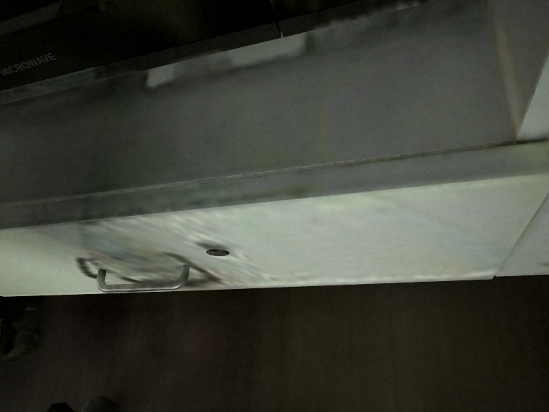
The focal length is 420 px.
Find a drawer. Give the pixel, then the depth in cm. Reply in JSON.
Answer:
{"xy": [363, 212], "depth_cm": 27.5}

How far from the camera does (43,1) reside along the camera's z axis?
280 mm

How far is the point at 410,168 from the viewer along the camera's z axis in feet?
0.795

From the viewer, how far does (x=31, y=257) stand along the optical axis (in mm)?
412

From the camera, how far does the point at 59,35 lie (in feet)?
1.013

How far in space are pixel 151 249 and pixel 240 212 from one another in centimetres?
13.0

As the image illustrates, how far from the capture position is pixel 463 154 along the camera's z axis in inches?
9.27

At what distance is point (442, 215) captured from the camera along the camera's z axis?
0.907ft

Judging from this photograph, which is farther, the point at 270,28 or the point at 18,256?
the point at 18,256

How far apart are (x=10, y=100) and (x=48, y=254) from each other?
14.5 centimetres

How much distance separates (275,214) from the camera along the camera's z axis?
28.4 centimetres

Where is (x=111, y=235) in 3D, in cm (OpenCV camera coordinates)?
(-13.2, 2.4, 33.8)

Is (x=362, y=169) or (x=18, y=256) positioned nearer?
(x=362, y=169)

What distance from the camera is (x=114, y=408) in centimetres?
62.2

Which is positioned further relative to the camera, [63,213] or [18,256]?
[18,256]

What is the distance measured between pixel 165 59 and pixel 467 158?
233 millimetres

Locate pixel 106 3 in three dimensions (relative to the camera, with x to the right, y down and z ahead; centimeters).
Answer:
(-11.3, -13.6, 28.2)

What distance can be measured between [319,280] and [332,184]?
23.3 cm
